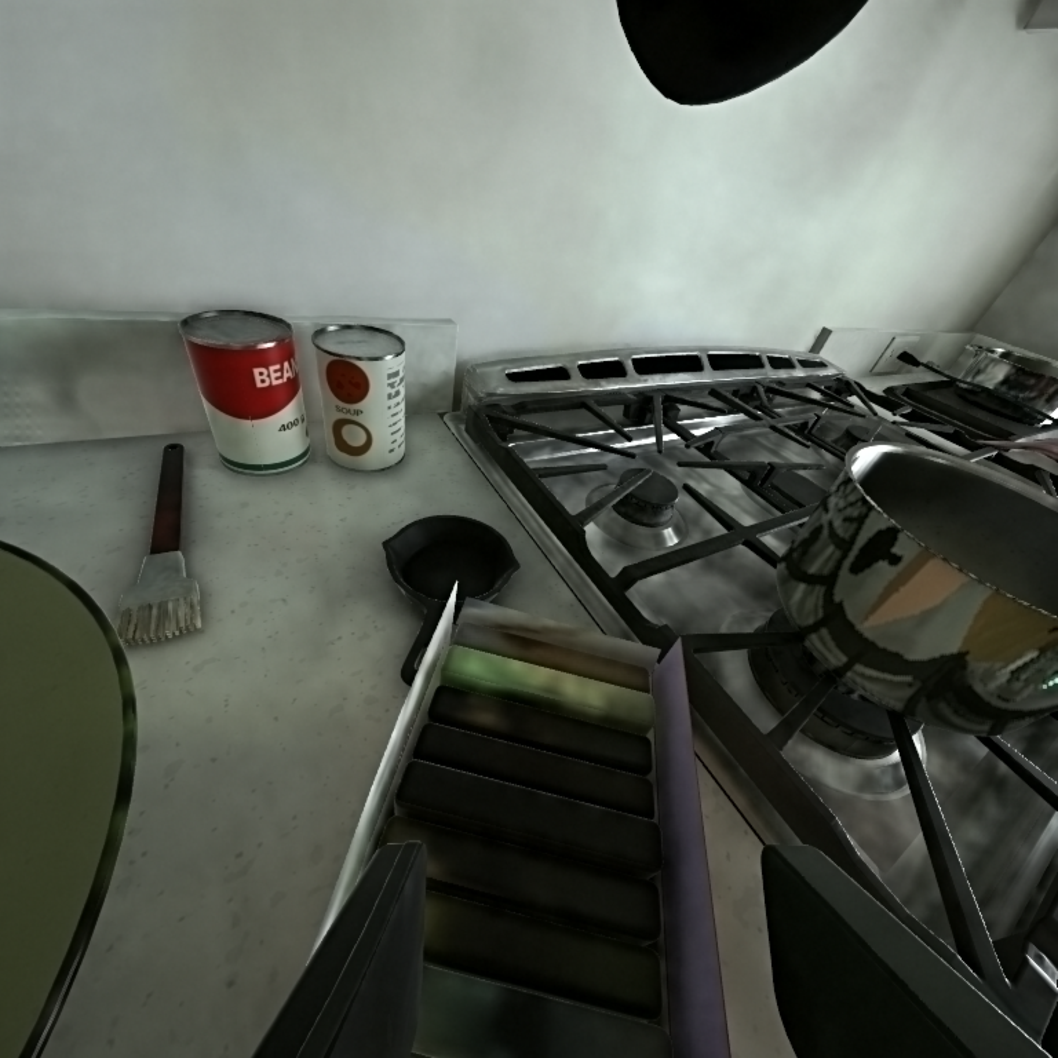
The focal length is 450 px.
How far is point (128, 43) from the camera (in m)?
0.28
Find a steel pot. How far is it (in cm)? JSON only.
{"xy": [929, 543], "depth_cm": 34.5}
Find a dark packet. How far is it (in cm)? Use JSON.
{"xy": [481, 712], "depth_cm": 15.6}
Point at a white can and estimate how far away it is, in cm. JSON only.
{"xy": [345, 382], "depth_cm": 36.7}
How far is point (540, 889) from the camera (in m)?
0.12
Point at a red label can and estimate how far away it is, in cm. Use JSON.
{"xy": [252, 365], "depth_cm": 33.6}
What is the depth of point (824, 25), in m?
0.17
